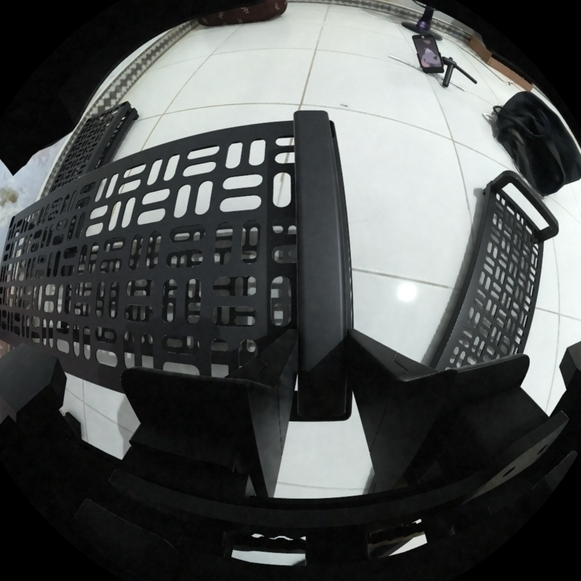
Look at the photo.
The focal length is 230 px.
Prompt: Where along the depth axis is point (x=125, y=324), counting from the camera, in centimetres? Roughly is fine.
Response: 14

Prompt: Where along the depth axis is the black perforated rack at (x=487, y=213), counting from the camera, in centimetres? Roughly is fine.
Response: 33

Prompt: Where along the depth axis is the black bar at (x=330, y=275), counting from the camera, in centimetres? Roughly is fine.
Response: 10

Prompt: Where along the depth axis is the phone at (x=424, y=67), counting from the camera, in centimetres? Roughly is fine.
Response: 44

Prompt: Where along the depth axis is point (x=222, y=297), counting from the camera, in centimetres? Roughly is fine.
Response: 13

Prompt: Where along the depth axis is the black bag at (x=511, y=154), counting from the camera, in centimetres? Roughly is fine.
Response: 39

